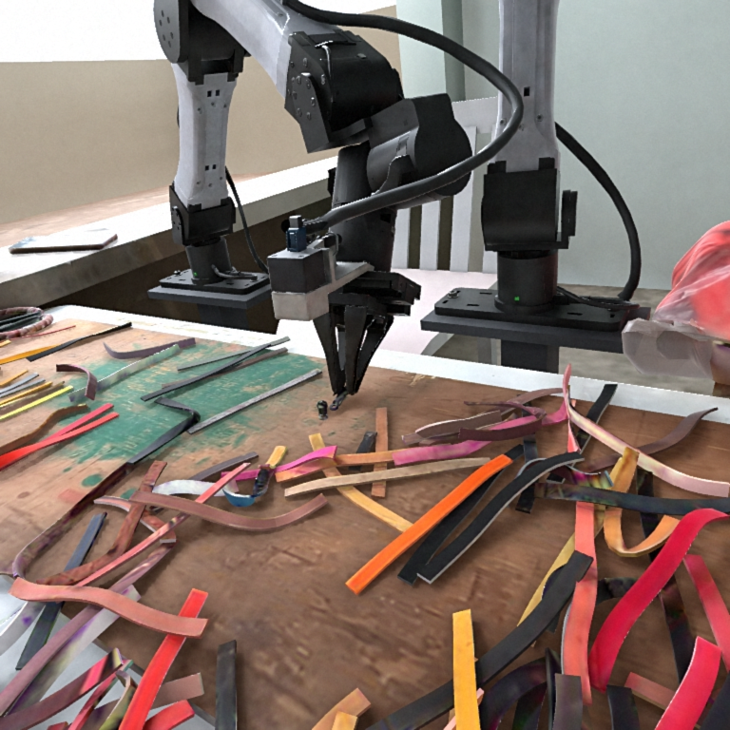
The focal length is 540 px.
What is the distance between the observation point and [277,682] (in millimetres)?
240

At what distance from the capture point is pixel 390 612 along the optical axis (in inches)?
10.48

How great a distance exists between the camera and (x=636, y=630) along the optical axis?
242 millimetres

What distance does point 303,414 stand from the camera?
0.455 metres

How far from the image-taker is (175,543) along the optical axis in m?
0.325

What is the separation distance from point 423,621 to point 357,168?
0.336 m

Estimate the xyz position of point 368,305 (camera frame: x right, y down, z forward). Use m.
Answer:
(0.003, -0.048, 0.429)

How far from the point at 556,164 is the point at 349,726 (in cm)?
46.6

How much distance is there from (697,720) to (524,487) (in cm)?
13.6

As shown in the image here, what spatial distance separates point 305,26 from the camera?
439mm

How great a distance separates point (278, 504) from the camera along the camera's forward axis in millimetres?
352

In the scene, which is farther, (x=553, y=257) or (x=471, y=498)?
(x=553, y=257)

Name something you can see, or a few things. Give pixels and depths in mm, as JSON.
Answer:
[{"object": "bent charcoal strip", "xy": [196, 416], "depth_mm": 459}, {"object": "dark grey strip", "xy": [542, 489], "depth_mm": 324}, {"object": "wavy terracotta strip", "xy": [27, 588], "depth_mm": 294}]

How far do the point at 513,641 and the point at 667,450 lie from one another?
0.193 meters

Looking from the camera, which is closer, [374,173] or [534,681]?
[534,681]

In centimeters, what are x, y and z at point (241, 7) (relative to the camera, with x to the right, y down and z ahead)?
(-10.8, -31.5, 47.1)

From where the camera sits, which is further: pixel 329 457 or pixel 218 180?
pixel 218 180

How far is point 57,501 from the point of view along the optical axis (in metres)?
0.384
